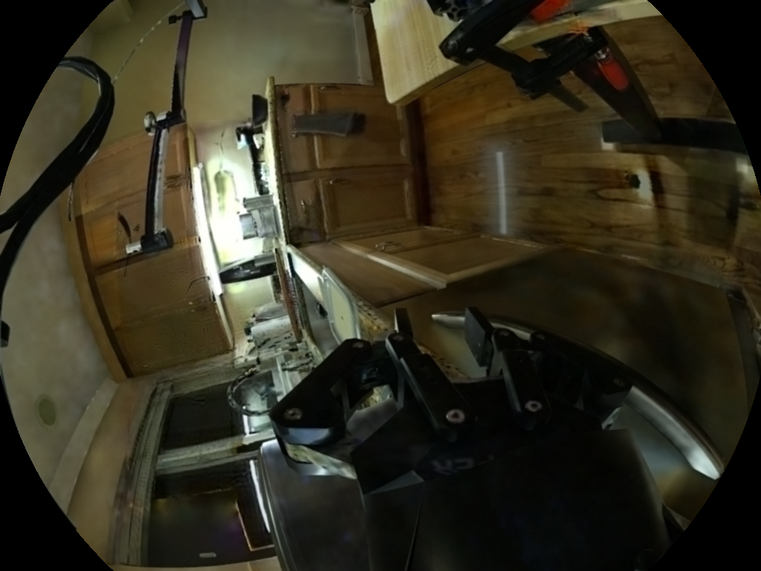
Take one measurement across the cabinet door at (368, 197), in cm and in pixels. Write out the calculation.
Real size ~ 30.7 cm
Opposite edges: (366, 174), (372, 229)
Size in pixels = sqrt((372 - 366)**2 + (229 - 174)**2) = 55 px
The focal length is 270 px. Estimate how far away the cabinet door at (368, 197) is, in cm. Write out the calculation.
Depth = focal length * real size / size in pixels = 270 * 30.7 / 55 = 150.7 cm
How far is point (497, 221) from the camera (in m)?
1.186
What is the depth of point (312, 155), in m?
1.234
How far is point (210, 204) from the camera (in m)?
1.533
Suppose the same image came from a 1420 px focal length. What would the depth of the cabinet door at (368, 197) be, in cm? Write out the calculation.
Depth = focal length * real size / size in pixels = 1420 * 30.7 / 55 = 792.6 cm
